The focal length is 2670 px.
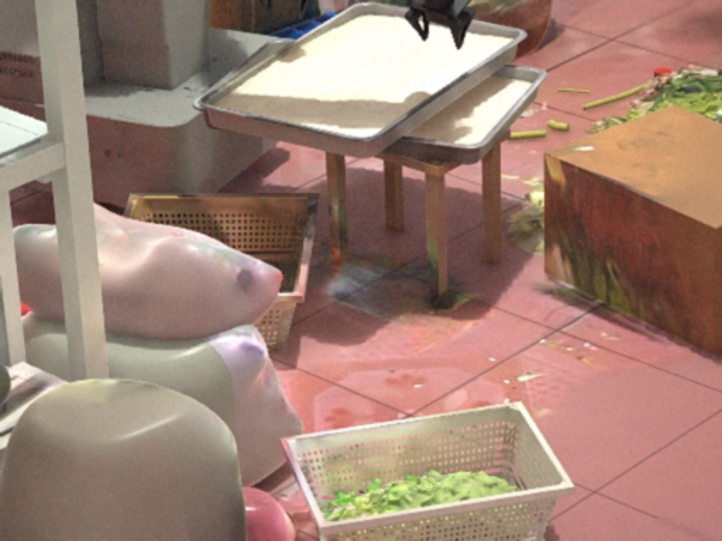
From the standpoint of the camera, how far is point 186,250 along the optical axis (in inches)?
166.78

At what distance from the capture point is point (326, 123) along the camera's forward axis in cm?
484.9

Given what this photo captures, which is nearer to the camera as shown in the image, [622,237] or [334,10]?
[622,237]

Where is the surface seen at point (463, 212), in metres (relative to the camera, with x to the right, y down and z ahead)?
(0.204, -0.116, 5.316)

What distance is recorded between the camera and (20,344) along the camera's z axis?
4.22m

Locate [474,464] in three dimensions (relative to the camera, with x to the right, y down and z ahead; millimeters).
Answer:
(188, 322, 4429)

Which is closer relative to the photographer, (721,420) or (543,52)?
(721,420)

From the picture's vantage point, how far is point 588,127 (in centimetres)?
567.4

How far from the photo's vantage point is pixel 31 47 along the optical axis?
5207 millimetres

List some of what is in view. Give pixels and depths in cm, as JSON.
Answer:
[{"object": "silver metal tray", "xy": [323, 104], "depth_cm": 492.5}, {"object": "low wooden stool", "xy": [437, 258], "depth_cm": 495.1}, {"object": "brown mesh basket", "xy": [175, 202], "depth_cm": 513.8}]

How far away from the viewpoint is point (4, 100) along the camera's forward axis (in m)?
5.26

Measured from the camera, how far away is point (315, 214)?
5034 millimetres

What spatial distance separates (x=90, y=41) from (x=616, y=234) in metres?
1.16

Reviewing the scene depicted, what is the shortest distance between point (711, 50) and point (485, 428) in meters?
1.94

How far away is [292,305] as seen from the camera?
4754 millimetres

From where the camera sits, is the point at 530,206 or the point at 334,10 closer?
the point at 530,206

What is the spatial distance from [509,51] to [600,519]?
1199mm

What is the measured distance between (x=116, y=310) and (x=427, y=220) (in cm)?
85.7
